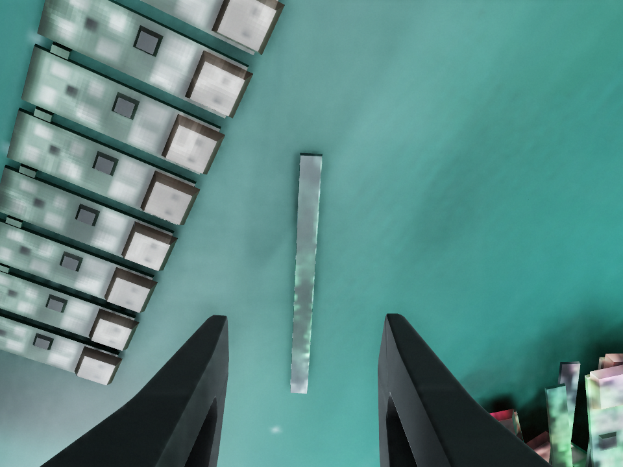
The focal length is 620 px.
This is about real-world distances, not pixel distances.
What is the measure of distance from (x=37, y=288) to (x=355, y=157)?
0.070 meters

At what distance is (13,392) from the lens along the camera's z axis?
148 millimetres

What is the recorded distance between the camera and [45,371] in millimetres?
144

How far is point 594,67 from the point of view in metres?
0.101

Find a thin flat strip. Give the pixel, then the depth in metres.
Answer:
[305,240], 0.120 metres

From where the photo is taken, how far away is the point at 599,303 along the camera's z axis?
129 mm

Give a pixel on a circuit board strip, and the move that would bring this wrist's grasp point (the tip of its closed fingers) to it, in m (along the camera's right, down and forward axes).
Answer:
(38,348), offset (-0.059, 0.005, 0.020)

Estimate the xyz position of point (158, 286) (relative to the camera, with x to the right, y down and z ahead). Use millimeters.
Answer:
(-31, 11, 129)

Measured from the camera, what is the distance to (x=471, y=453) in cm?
6.9

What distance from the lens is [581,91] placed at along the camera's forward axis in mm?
103

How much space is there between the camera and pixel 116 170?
112mm

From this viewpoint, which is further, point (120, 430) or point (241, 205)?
point (241, 205)

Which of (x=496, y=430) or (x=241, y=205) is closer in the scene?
(x=496, y=430)

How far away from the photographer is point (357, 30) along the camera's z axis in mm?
98

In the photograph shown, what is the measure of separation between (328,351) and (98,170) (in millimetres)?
62

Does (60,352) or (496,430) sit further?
(60,352)

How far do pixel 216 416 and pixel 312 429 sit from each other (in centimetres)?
5.3

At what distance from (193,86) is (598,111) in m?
0.068

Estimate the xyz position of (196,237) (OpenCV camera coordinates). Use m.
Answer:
(-0.022, 0.001, 0.122)
